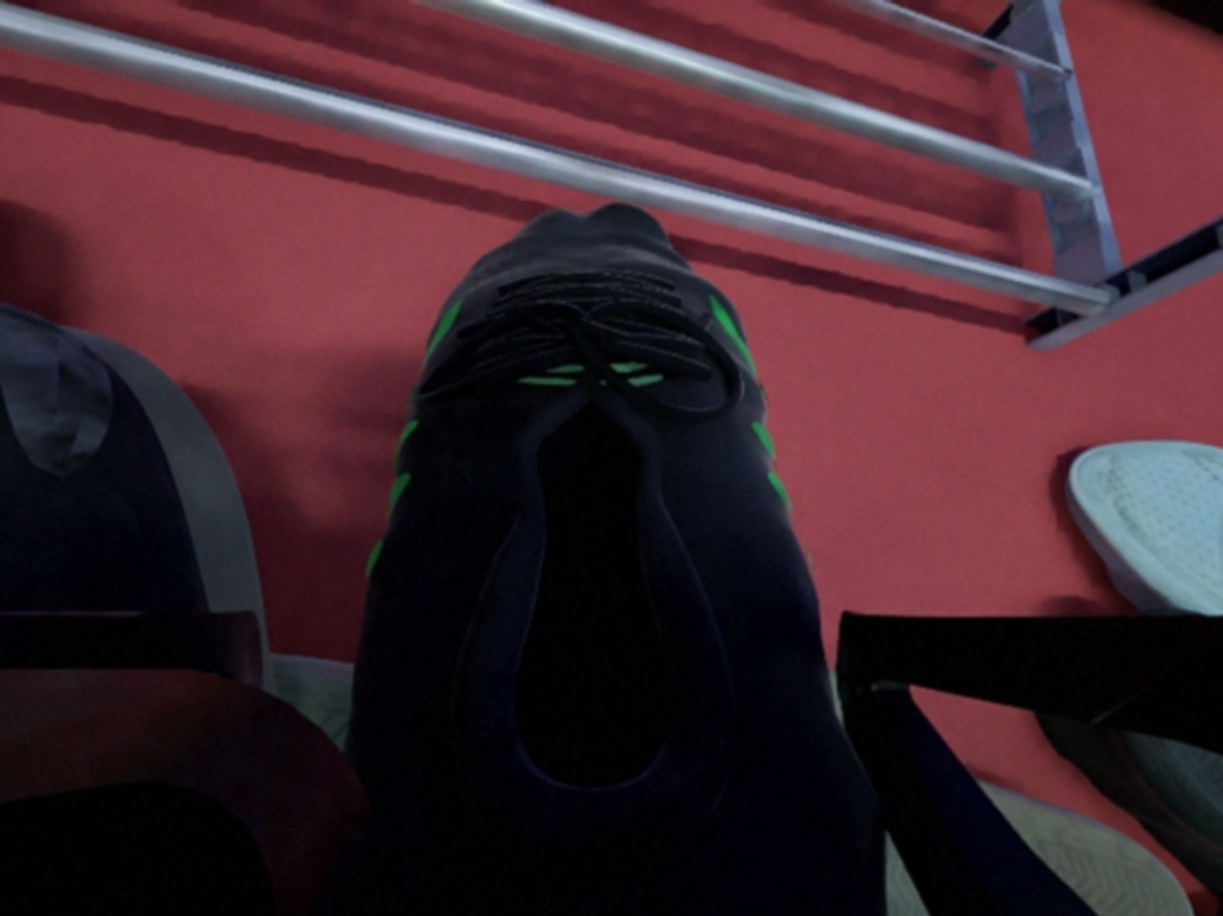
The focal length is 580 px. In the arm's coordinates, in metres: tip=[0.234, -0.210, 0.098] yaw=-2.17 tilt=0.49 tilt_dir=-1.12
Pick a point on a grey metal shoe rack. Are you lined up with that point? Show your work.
Grey metal shoe rack: pixel (1056, 106)
Going straight down, the gripper lands at: (525, 649)
Offset right in the picture ~ 0.304 m
Offset up in the picture ~ 0.291 m
Picture right, in the arm's axes = (cos(yaw), sin(yaw)) = (cos(-2.17), sin(-2.17)) = (-0.564, -0.826)
Picture up, in the arm's axes = (-sin(yaw), cos(yaw)) = (0.826, -0.564)
Move = offset right * picture right + offset up * picture up = 0.304 * (-0.564, -0.826) + 0.291 * (0.826, -0.564) = (0.069, -0.415) m
New position = tip + move = (0.234, -0.210) + (0.069, -0.415) = (0.303, -0.625) m
Length of the move = sqrt(0.069**2 + (-0.415)**2) = 0.421 m
Lined up (within 0.02 m)? 0.421 >= 0.02, so no
